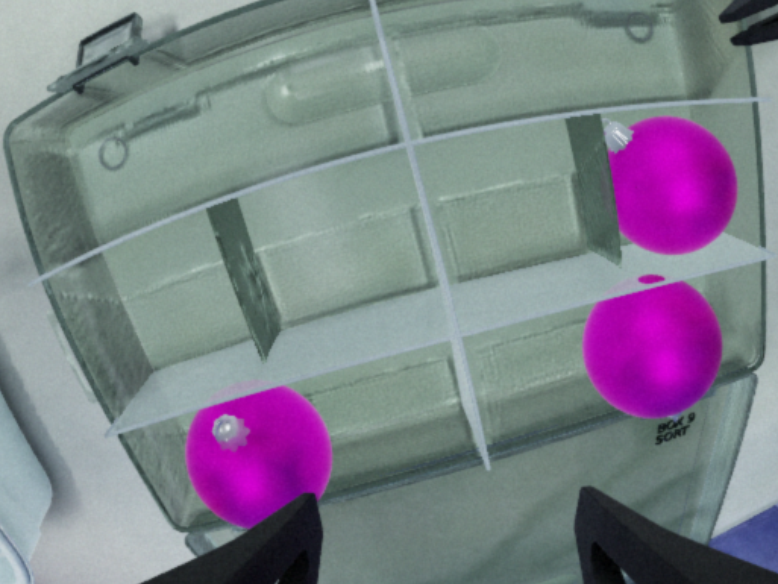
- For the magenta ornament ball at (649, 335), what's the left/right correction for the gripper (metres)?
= right: 0.07
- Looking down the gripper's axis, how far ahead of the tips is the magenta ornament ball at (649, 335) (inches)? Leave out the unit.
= 2
